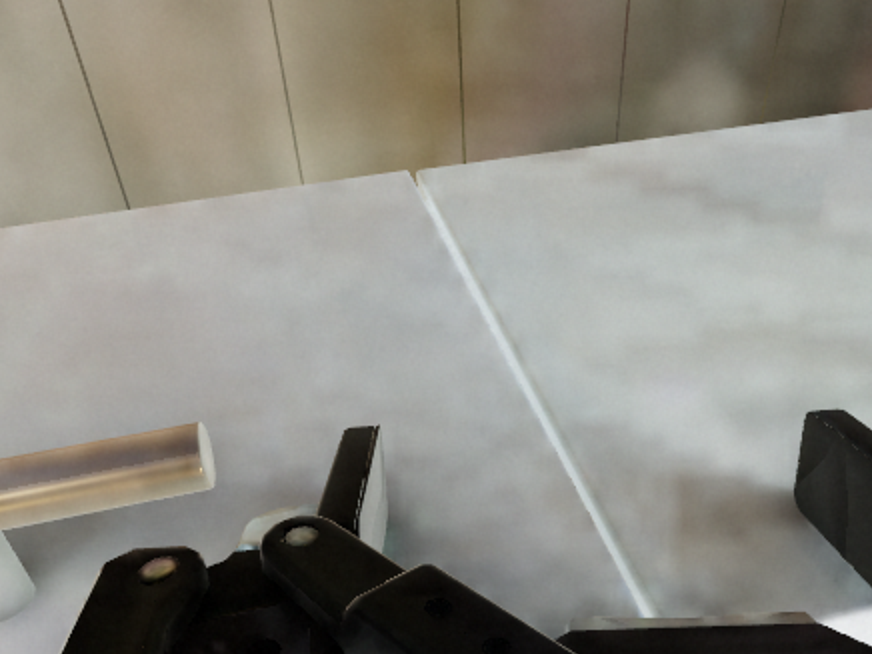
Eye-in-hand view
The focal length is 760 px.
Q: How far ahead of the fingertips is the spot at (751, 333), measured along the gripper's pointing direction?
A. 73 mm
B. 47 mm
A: B. 47 mm
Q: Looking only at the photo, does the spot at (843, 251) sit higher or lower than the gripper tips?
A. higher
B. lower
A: A. higher
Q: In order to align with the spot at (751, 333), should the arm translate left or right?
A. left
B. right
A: B. right
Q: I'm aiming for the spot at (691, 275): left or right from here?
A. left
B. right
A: B. right
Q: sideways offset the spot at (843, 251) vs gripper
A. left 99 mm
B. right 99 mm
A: B. right 99 mm
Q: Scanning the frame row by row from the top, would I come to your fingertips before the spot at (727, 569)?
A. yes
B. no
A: A. yes
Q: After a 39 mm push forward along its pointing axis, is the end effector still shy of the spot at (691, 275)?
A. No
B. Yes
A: B. Yes
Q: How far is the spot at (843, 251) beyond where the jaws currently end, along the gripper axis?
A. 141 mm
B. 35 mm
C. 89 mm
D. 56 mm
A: C. 89 mm
